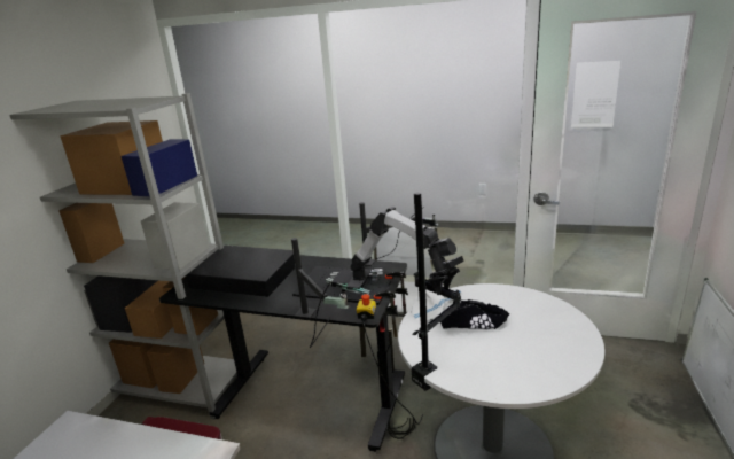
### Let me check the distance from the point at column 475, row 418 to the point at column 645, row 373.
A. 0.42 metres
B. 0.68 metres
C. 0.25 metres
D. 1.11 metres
D

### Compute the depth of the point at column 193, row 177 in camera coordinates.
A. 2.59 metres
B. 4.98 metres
A

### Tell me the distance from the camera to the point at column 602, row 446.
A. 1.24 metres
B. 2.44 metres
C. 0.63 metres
B

